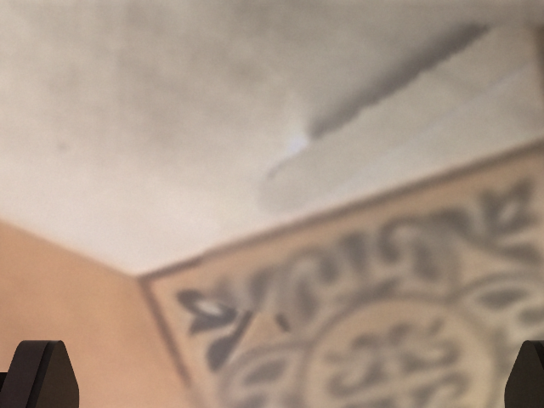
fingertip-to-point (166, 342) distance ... 6.0 centimeters.
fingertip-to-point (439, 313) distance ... 6.5 centimeters.
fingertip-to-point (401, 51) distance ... 7.5 centimeters.
